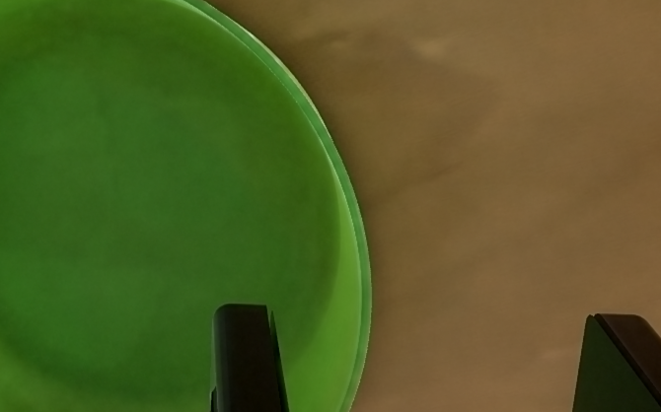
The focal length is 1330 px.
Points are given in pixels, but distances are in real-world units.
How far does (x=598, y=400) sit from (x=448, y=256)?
0.12 meters

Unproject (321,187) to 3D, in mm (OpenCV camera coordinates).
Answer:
(-2, -4, 272)

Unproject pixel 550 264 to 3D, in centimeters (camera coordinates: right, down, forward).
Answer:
(4.4, 1.2, 27.3)

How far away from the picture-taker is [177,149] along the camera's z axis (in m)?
0.28

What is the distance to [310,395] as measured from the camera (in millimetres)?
259

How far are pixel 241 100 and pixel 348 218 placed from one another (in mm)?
47

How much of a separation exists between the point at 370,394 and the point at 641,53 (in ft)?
0.30

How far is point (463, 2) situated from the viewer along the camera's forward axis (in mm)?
262

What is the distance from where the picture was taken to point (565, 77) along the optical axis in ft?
0.86

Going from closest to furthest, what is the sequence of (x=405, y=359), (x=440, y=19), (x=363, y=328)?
1. (x=363, y=328)
2. (x=440, y=19)
3. (x=405, y=359)

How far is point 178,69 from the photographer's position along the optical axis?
273 mm

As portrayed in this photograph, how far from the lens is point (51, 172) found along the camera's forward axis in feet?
0.93

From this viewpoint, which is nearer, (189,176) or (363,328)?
(363,328)

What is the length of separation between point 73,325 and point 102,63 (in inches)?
2.36

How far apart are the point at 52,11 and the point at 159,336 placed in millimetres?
74

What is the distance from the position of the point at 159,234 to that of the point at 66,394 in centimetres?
4.4

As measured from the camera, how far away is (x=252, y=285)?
0.28 meters

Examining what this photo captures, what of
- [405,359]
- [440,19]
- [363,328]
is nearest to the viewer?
[363,328]

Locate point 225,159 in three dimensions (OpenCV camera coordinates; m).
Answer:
(-0.022, -0.010, 0.277)

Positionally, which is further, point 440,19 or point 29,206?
point 29,206

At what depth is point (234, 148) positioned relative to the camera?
0.28m

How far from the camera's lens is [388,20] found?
0.27 m
